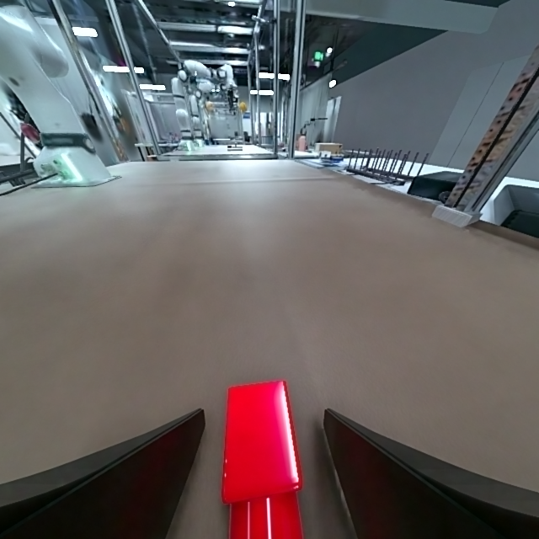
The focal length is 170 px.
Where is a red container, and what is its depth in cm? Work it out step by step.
Pixel: (255, 431)
Opposite edges: (224, 460), (298, 459)
Size in the image = √((298 − 224)² + (460 − 459)²) = 74 px
True size ≈ 3.0 cm
Depth = focal length × true size / size in the image = 170 × 3.0 / 74 = 6.9 cm
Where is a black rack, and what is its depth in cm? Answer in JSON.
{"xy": [381, 178], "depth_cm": 69.5}
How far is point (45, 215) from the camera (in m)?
0.36
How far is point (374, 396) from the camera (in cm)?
11.2
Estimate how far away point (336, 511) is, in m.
0.08
